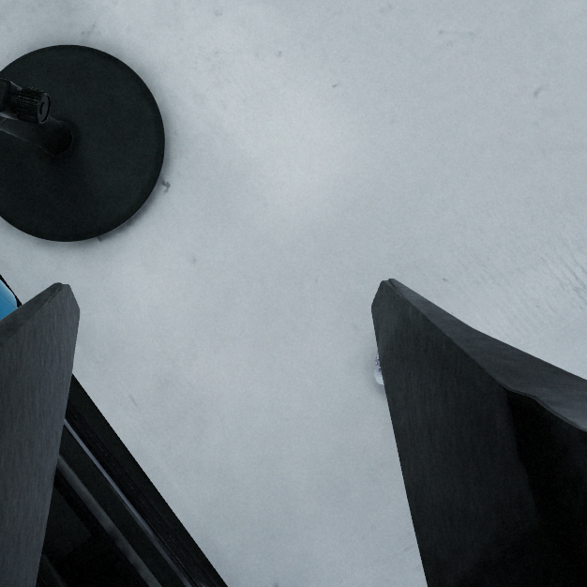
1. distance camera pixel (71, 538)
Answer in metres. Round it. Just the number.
0.37
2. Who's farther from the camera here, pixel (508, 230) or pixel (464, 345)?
pixel (508, 230)
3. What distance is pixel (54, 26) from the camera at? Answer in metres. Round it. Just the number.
0.38
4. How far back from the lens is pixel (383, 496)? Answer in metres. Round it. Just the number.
0.40
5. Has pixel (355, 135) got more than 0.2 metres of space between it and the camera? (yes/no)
yes
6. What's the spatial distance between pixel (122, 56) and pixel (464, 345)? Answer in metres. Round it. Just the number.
0.34
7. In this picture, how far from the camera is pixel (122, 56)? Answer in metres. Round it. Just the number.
0.38
